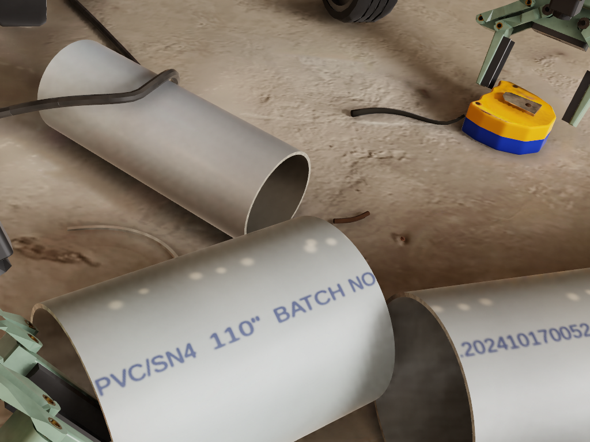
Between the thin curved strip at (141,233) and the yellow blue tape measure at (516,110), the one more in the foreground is the thin curved strip.
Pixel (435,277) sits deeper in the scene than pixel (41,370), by 24.0 centimeters.
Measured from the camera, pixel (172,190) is 55.3 centimeters away.
